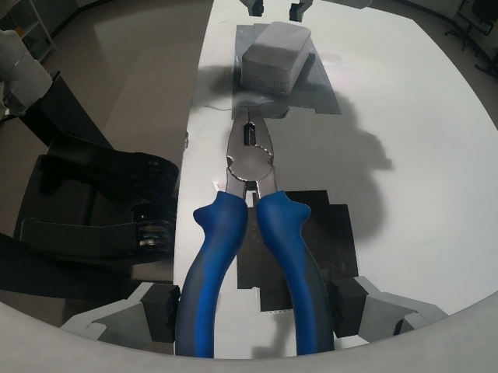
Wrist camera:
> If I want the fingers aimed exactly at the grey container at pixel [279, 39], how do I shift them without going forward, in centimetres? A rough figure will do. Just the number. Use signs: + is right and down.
5, -27
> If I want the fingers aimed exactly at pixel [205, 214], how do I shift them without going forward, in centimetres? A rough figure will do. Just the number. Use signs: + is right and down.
-2, -3
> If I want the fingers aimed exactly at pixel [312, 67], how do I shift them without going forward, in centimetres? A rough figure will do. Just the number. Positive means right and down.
12, -24
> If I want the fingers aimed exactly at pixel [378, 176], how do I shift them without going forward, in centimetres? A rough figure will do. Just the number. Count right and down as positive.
18, -4
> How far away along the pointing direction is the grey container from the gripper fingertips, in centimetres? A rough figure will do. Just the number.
29
